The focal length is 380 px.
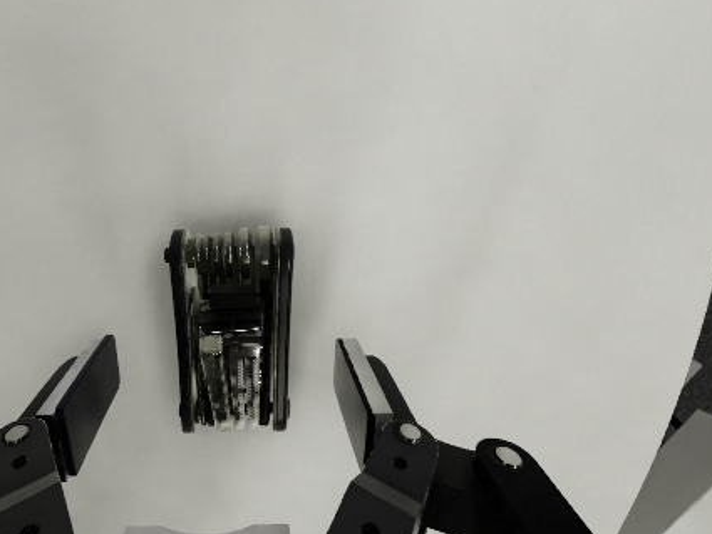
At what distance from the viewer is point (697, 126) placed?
176 mm

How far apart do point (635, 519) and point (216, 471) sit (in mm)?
242

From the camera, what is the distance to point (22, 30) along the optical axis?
90 millimetres

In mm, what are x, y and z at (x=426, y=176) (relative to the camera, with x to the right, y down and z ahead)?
(21, -38, 154)

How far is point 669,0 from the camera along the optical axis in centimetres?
15.3

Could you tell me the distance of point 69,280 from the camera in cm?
12.8

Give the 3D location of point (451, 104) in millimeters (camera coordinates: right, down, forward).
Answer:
(29, -62, 145)

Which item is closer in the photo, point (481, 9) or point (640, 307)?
point (481, 9)

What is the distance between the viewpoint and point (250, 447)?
185mm

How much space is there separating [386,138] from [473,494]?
10.7 cm

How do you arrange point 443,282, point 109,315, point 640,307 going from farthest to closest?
1. point 640,307
2. point 443,282
3. point 109,315

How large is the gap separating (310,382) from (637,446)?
0.162m

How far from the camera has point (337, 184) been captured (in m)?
0.145

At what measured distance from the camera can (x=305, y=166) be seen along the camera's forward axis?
5.44 inches

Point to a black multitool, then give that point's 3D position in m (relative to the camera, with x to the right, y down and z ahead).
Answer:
[243,333], at (-0.041, 0.021, 0.124)

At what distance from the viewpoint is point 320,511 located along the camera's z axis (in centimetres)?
21.2

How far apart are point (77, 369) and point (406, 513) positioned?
92 millimetres

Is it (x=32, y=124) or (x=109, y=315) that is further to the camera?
(x=109, y=315)
